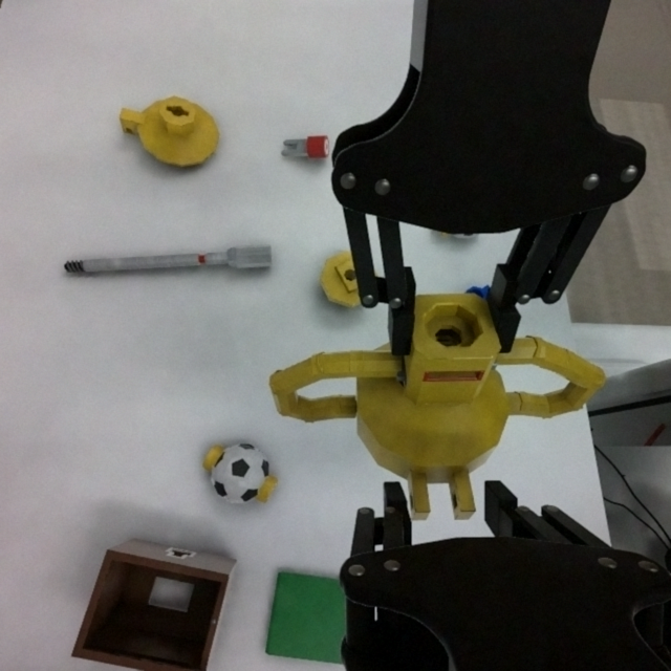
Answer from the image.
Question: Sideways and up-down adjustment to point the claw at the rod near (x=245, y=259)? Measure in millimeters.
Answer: Move the gripper 127 mm left and 127 mm up.

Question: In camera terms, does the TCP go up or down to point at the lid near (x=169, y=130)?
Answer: Shift up.

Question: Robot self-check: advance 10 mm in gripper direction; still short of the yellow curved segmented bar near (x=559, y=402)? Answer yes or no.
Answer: Yes

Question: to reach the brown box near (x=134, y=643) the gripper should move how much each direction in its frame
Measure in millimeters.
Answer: 175 mm left, 129 mm down and 78 mm forward to get there.

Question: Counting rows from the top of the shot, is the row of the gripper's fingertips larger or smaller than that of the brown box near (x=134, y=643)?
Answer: The row number is smaller for the gripper's fingertips.

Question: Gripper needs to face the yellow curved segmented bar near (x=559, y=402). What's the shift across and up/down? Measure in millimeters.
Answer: Move 64 mm right and 38 mm up to align with the yellow curved segmented bar near (x=559, y=402).

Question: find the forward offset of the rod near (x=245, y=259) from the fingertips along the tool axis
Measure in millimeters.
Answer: It's 196 mm.

